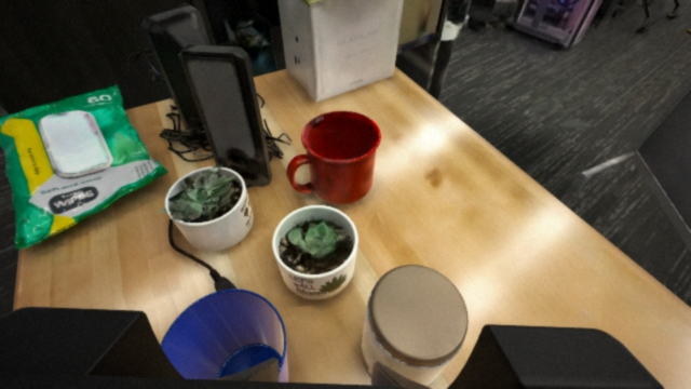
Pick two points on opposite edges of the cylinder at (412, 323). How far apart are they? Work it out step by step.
Real span ≈ 6.7 cm
Opposite edges: (366, 315), (466, 334)
Apparent span = √((466 - 366)² + (334 - 315)²) = 102 px
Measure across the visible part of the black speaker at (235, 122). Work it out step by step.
Real span ≈ 17.3 cm
Opposite edges: (210, 45), (257, 186)
Apparent span = √((257 - 210)² + (186 - 45)²) = 149 px
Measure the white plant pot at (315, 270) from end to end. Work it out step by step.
Real span ≈ 9.2 cm
Opposite edges: (315, 205), (315, 299)
Apparent span = 299 - 205 = 94 px
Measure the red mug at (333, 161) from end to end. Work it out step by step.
Real span ≈ 11.2 cm
Opposite edges: (321, 199), (351, 111)
Apparent span = √((351 - 321)² + (199 - 111)²) = 93 px
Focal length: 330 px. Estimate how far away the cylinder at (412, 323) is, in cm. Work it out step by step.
Distance from the camera = focal length × real span / apparent span = 330 × 6.7 / 102 = 21.7 cm
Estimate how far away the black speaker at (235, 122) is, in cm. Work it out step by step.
Distance from the camera = focal length × real span / apparent span = 330 × 17.3 / 149 = 38.3 cm
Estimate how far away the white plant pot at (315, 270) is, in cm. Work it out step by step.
Distance from the camera = focal length × real span / apparent span = 330 × 9.2 / 94 = 32.3 cm
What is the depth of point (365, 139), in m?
0.413
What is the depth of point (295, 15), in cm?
48.8
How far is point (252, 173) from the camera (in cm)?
41.7
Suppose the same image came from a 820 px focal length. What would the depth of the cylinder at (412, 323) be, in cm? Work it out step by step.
Distance from the camera = focal length × real span / apparent span = 820 × 6.7 / 102 = 53.9 cm
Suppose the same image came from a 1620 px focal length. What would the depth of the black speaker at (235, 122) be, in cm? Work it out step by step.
Distance from the camera = focal length × real span / apparent span = 1620 × 17.3 / 149 = 188.1 cm
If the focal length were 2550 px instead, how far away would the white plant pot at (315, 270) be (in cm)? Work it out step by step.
Distance from the camera = focal length × real span / apparent span = 2550 × 9.2 / 94 = 249.6 cm
